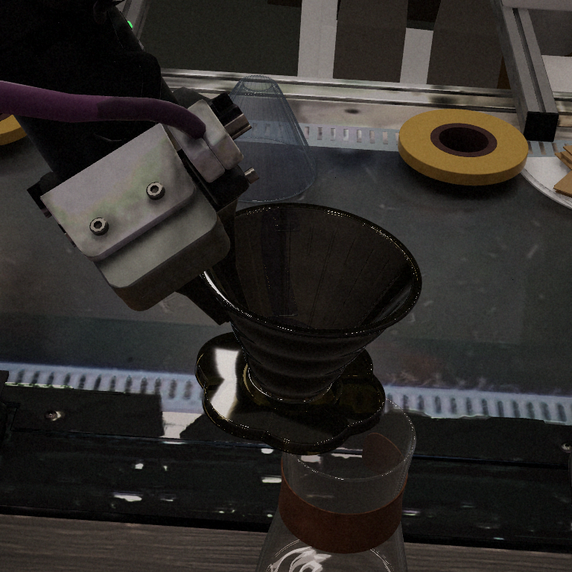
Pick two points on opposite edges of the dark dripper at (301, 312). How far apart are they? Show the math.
Physical span ≈ 12.2 cm
Opposite edges: (262, 441), (333, 208)
Apparent span = √((333 - 262)² + (441 - 208)²) = 244 px
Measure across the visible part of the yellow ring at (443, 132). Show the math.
Physical span ≈ 11.7 cm
Opposite edges: (398, 136), (527, 157)
Apparent span = √((527 - 398)² + (157 - 136)²) = 131 px
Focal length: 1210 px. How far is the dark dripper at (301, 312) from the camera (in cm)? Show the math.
Depth = focal length · physical span / apparent span = 1210 · 12.2 / 244 = 60.5 cm
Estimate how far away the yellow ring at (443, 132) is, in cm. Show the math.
Depth = focal length · physical span / apparent span = 1210 · 11.7 / 131 = 108.1 cm
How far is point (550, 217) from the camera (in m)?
1.06
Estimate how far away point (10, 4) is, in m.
0.44
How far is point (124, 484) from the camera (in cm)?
78.2
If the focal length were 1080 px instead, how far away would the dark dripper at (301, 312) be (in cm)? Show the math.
Depth = focal length · physical span / apparent span = 1080 · 12.2 / 244 = 54.0 cm
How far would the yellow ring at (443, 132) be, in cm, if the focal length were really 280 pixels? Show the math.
Depth = focal length · physical span / apparent span = 280 · 11.7 / 131 = 25.0 cm
